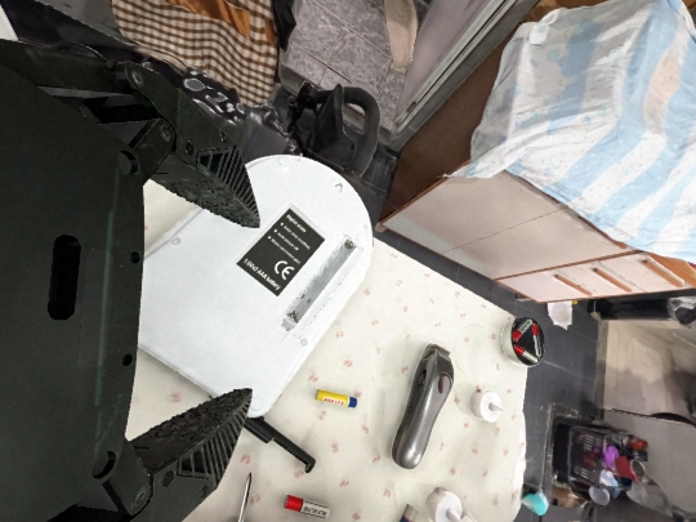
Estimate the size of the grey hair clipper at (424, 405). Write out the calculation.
True size: about 13.3 cm
Edges: (403, 469), (444, 348)
Size in the image = sqrt((444 - 403)^2 + (469 - 348)^2) = 128 px
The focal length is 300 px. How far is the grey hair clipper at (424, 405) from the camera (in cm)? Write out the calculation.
Distance = focal length * true size / size in the image = 300 * 13.3 / 128 = 31.2 cm
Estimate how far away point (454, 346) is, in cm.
37.6
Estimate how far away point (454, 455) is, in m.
0.351
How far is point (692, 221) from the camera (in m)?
1.052
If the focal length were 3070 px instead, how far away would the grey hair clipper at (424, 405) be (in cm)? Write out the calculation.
Distance = focal length * true size / size in the image = 3070 * 13.3 / 128 = 319.0 cm
